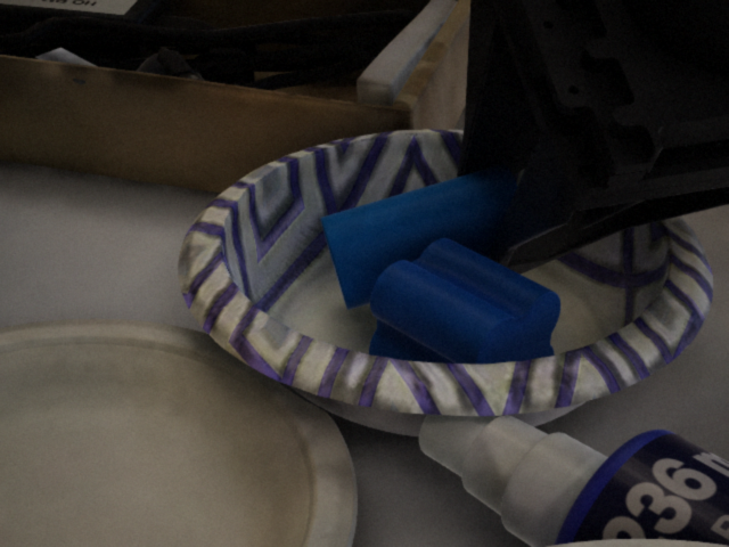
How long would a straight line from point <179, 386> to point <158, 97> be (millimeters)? 133 mm.
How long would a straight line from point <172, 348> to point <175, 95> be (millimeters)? 121 mm.
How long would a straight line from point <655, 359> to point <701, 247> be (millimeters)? 60 mm.
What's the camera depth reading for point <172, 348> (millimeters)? 352 mm.
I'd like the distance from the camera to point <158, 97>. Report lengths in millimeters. 440 mm.
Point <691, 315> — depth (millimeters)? 329 mm.
